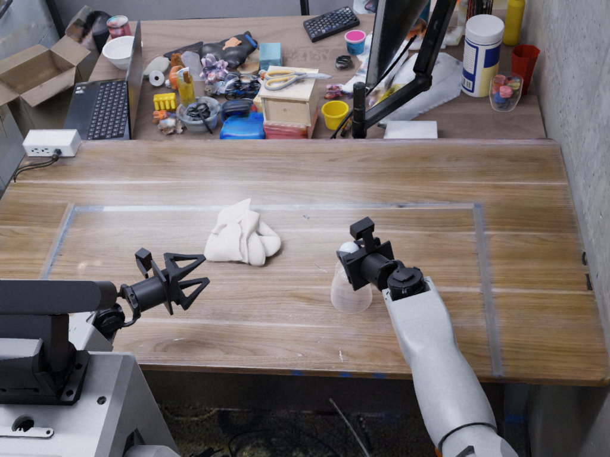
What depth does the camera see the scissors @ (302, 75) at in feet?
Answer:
Estimated at 6.6 feet.
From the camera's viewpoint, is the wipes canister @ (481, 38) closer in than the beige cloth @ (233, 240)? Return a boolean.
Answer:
False
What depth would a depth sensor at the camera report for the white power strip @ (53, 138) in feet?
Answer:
Maybe 6.6 feet.
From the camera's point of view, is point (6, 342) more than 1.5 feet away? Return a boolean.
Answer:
True
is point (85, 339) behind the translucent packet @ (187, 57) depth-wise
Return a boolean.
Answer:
False
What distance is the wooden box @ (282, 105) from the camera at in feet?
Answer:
Roughly 6.7 feet.
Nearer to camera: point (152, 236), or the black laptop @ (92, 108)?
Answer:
Point (152, 236) sits closer.
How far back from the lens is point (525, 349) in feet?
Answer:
The depth is 4.9 feet.
